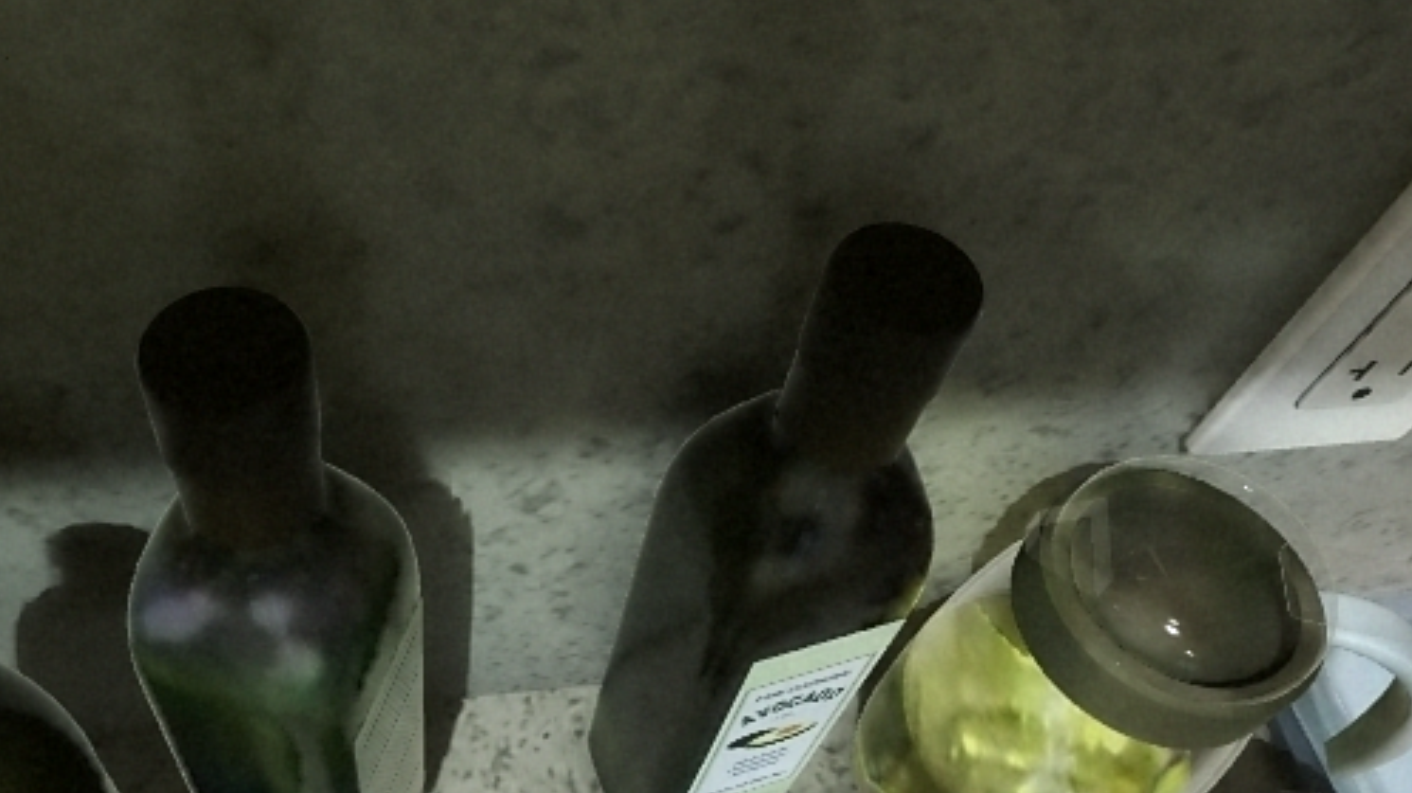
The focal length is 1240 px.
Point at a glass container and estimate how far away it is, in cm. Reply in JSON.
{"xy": [1112, 694], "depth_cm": 31.8}
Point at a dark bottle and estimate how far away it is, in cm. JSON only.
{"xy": [680, 751], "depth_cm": 34.7}
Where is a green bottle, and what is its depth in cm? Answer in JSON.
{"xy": [311, 709], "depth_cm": 26.2}
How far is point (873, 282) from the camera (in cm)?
23.0
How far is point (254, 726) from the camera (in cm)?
27.5
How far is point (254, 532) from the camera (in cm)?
23.6
